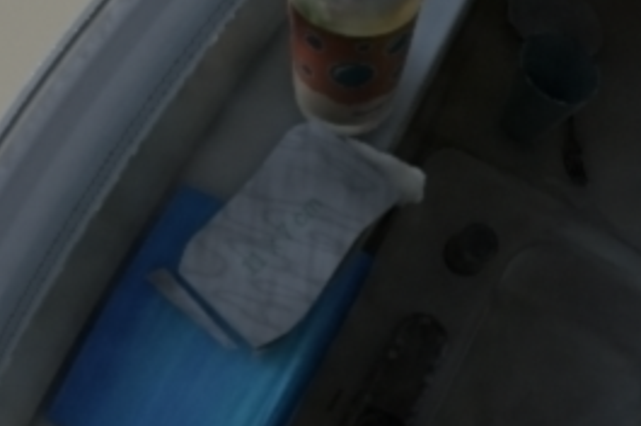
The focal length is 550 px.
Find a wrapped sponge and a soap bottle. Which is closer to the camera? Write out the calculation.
Wrapped sponge: pixel (267, 298), depth ≈ 27.6 cm
Soap bottle: pixel (373, 18), depth ≈ 20.9 cm
Compare the depths: 20.9 < 27.6
Closer: soap bottle
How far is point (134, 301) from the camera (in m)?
0.294
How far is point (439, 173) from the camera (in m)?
0.576
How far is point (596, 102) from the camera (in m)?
0.611
